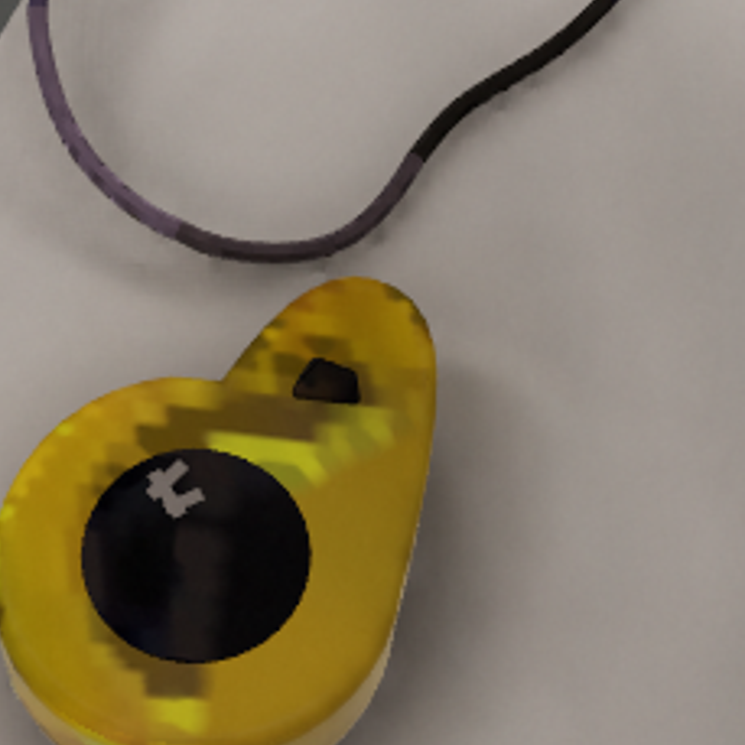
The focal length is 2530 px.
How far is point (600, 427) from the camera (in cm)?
31.2
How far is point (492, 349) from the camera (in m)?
0.317
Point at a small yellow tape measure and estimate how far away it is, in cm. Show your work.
Location: (177, 652)
Edges: (10, 681), (428, 466)
Size in the image = sqrt((428 - 10)**2 + (681 - 466)**2) = 470 px
Real size ~ 5.3 cm
Depth = focal length * real size / size in the image = 2530 * 5.3 / 470 = 28.5 cm
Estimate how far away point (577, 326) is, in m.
0.319
